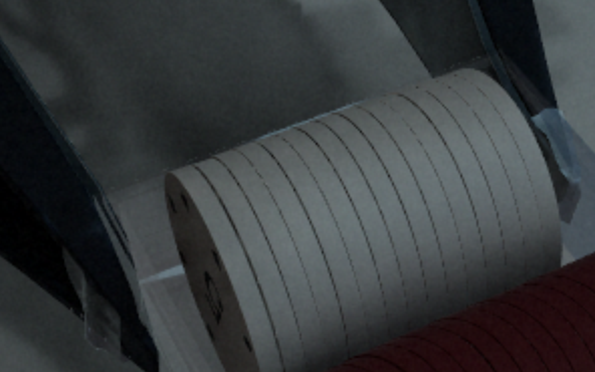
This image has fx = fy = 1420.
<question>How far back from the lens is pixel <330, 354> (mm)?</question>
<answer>Its depth is about 197 mm.</answer>
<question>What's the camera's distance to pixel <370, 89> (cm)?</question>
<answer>Depth: 33.9 cm.</answer>
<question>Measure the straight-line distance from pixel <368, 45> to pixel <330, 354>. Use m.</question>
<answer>Close to 0.163 m.</answer>
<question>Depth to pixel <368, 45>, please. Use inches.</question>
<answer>It's 13.8 in away.</answer>
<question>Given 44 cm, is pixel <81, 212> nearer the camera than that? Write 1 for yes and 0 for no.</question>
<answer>1</answer>
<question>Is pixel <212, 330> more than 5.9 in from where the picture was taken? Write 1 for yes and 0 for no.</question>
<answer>1</answer>
